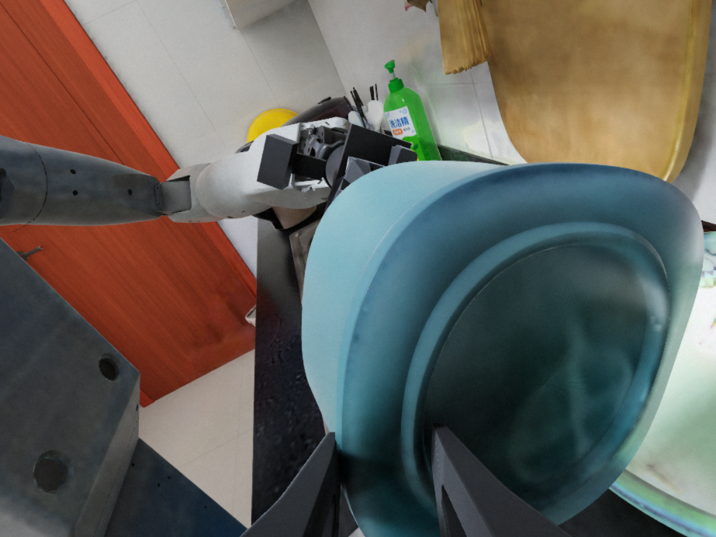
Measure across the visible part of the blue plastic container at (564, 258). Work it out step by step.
Physical size: about 13.7 cm
Edge pixels: (303, 362), (673, 366)
Size in pixels = sqrt((673 - 303)^2 + (366 - 362)^2) = 370 px
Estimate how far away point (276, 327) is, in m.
0.70
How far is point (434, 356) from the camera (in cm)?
9.1
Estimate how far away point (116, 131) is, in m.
1.57
